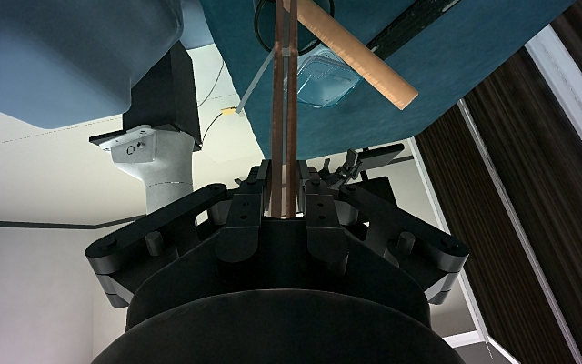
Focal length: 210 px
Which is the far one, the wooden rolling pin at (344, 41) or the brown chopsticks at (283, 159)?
The wooden rolling pin

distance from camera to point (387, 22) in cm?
39 cm

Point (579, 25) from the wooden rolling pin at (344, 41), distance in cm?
94 cm

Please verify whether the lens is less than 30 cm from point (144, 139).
No

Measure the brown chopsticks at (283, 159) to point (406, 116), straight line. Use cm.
79 cm

